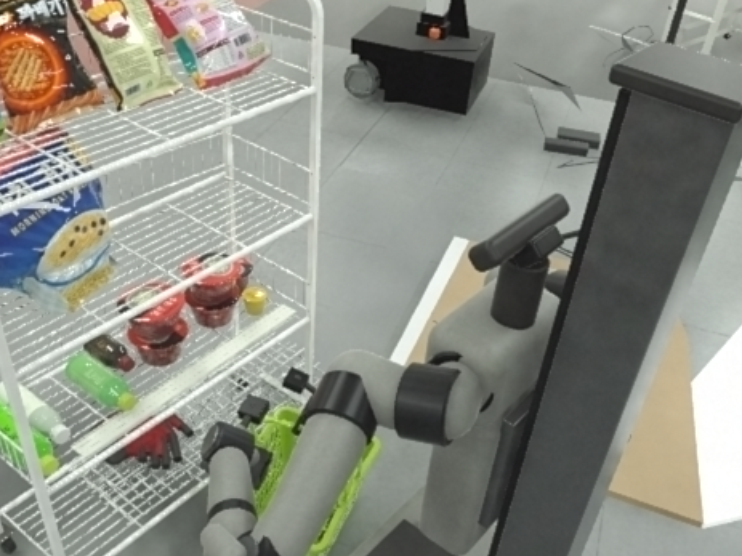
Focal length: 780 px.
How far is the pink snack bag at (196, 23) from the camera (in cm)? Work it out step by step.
True size ≈ 13.6 cm
Edge pixels: (170, 40), (233, 0)
Apparent size = √((233 - 170)² + (40 - 0)²) = 75 px
Distance from the camera = focal length · true size / apparent size = 780 · 13.6 / 75 = 141.4 cm
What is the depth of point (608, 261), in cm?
83.5
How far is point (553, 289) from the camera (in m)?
1.102
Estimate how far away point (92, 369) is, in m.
1.499
